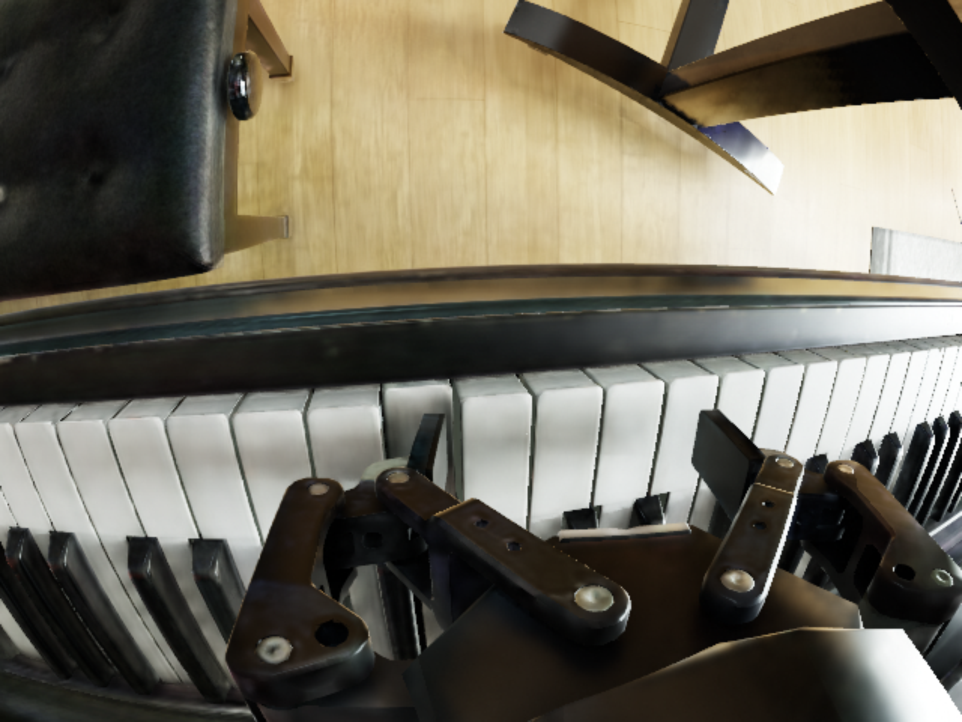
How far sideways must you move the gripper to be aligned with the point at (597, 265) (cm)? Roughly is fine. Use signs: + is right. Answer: +2
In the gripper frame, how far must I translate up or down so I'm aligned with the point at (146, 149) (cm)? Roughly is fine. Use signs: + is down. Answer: -15
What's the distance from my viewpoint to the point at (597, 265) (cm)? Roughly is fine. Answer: 22
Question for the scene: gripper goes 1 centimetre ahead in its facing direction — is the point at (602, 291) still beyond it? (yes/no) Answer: yes
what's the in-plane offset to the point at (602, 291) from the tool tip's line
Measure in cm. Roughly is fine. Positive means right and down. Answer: [+1, -4]
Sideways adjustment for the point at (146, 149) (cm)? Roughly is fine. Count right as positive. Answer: -31
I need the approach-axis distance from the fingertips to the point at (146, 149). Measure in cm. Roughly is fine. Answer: 19
